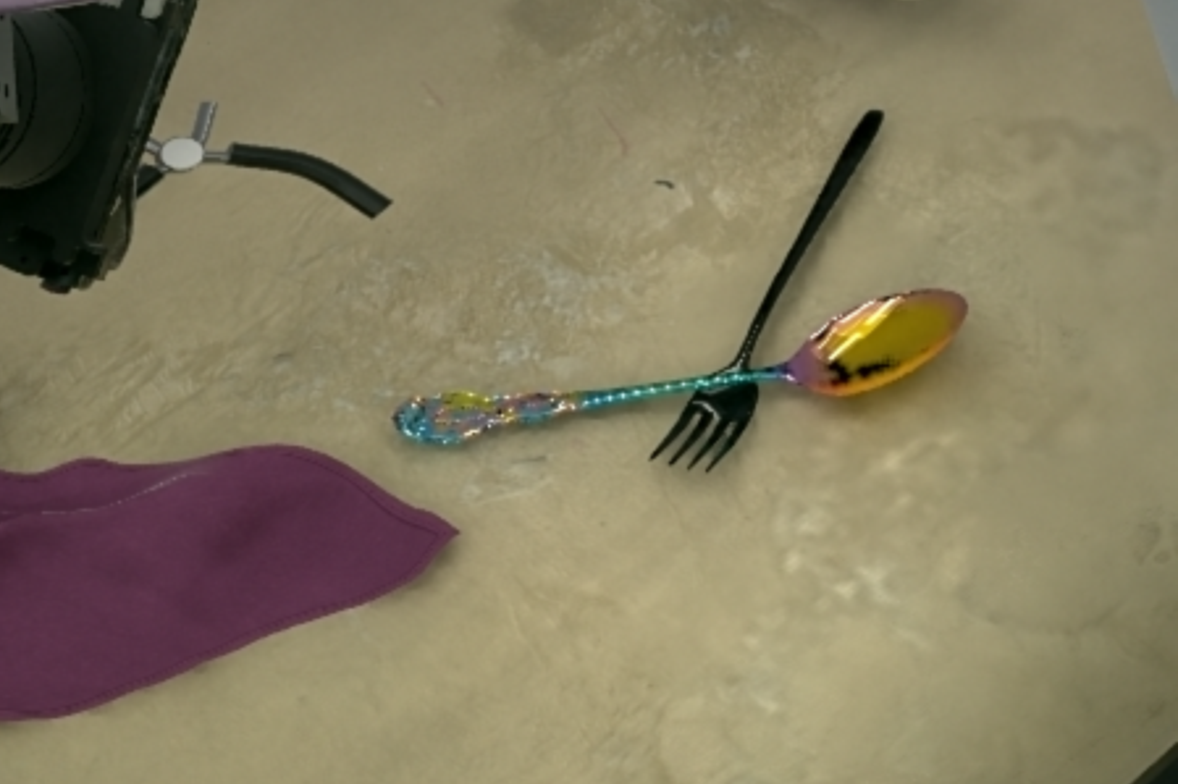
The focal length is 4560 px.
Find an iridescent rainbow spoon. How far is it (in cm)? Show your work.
Position in the image: (822, 365)
Endpoints: (414, 441), (960, 325)
Apparent span = √((960 − 414)² + (441 − 325)²) = 558 px
Actual span ≈ 19.4 cm
Distance from the camera = focal length × actual span ÷ apparent span = 4560 × 19.4 ÷ 558 = 158.5 cm
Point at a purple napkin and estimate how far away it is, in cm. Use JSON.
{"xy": [303, 533], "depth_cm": 156.4}
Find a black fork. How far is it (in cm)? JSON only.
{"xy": [819, 208], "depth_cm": 165.3}
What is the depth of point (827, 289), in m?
1.634
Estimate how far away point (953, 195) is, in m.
1.664
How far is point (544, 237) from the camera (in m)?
1.659
